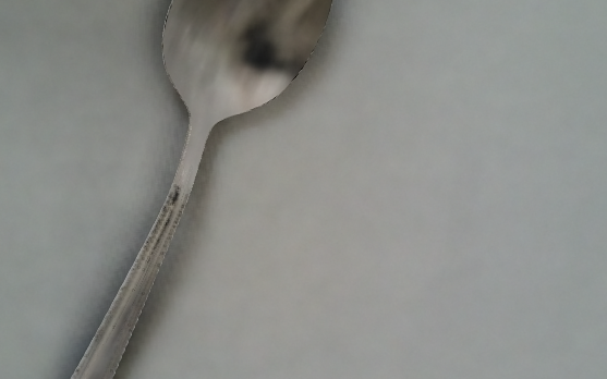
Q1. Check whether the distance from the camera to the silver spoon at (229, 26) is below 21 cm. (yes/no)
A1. Yes.

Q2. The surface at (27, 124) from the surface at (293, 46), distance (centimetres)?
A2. 6 cm.

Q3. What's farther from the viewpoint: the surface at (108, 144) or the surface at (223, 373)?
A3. The surface at (223, 373).

